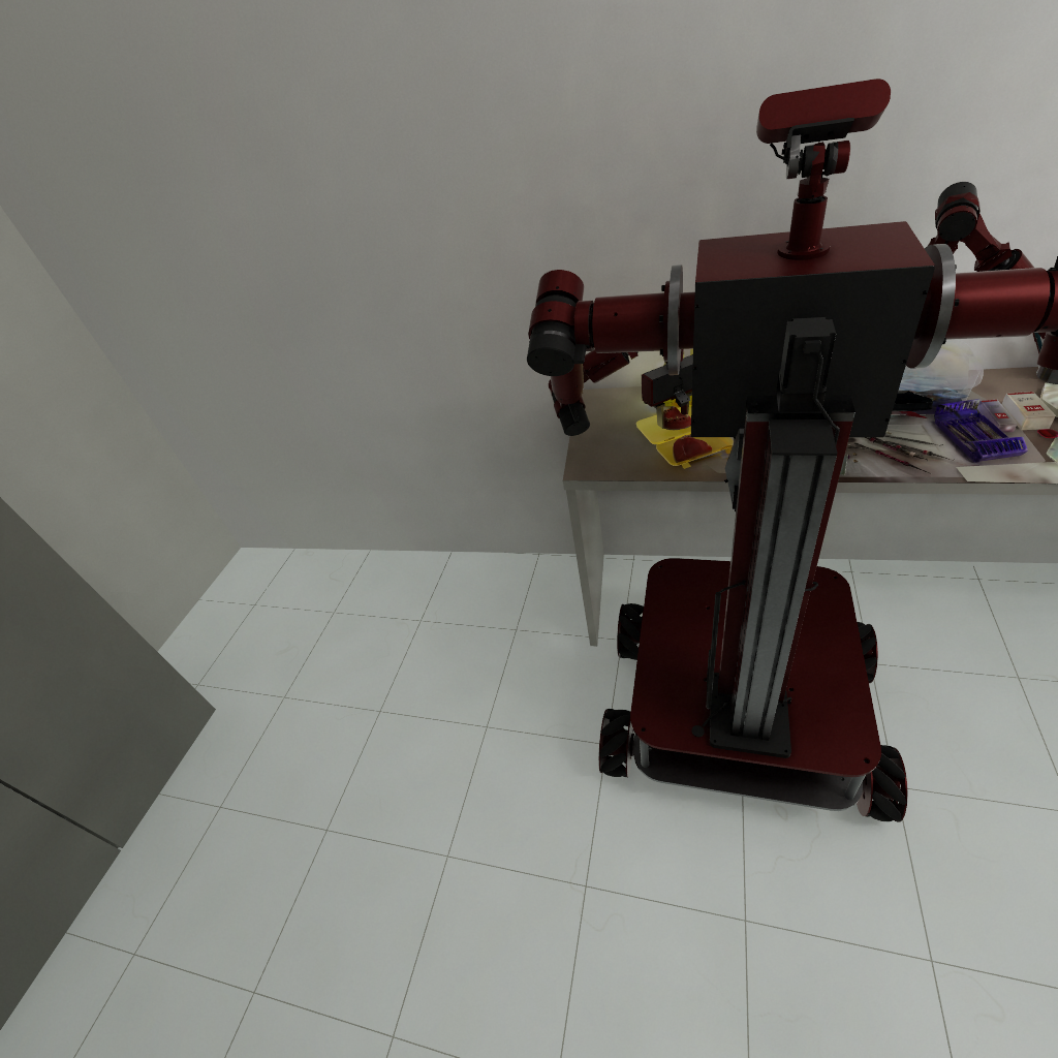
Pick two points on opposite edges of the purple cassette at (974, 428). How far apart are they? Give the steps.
Physical size ≈ 19.1 cm
Edges: (946, 403), (1007, 457)
Apparent size = √((1007 − 946)² + (457 − 403)²) = 81 px
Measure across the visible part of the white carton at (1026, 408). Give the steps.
Physical size ≈ 11.3 cm
Edges: (1012, 392), (1043, 428)
Apparent size = √((1043 − 1012)² + (428 − 392)²) = 48 px
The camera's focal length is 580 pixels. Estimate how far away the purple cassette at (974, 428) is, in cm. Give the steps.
Depth = focal length × physical size ÷ apparent size = 580 × 19.1 ÷ 81 = 136.8 cm
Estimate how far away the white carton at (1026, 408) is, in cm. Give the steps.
Depth = focal length × physical size ÷ apparent size = 580 × 11.3 ÷ 48 = 136.5 cm
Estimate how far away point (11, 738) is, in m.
1.386
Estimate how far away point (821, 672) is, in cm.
140.4
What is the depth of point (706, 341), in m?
0.901
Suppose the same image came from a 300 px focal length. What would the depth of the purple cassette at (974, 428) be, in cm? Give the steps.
Depth = focal length × physical size ÷ apparent size = 300 × 19.1 ÷ 81 = 70.7 cm
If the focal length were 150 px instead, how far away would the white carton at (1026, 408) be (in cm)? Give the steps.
Depth = focal length × physical size ÷ apparent size = 150 × 11.3 ÷ 48 = 35.3 cm
